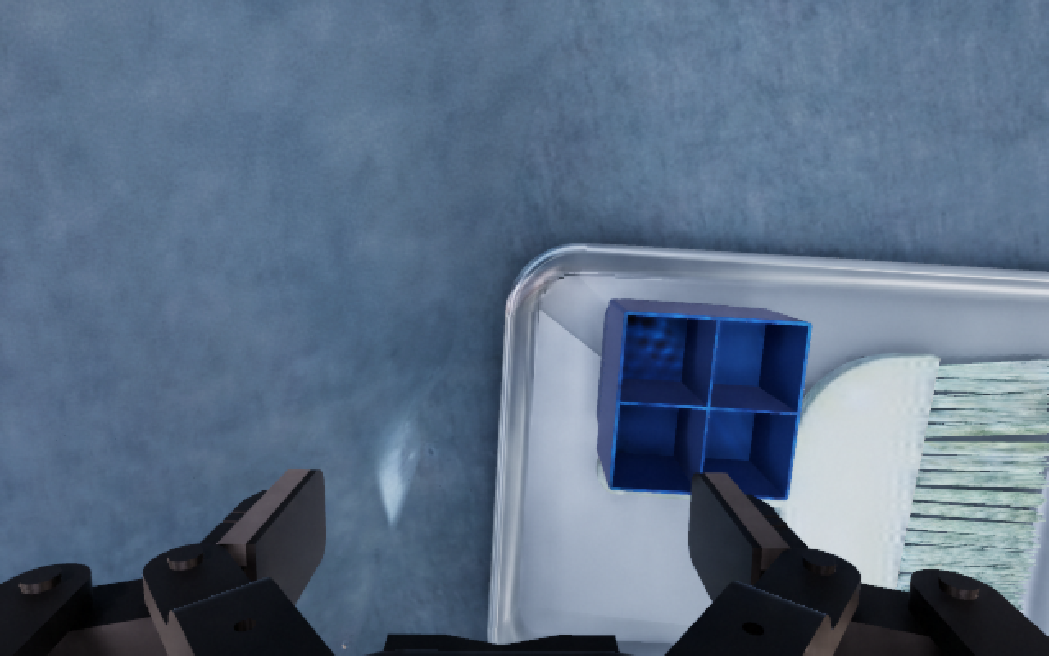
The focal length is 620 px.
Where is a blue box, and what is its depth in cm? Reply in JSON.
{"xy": [654, 386], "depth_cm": 23.6}
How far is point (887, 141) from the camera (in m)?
0.257
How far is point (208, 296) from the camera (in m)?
0.267
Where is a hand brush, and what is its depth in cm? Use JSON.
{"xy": [843, 494], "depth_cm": 27.0}
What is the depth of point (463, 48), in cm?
25.1
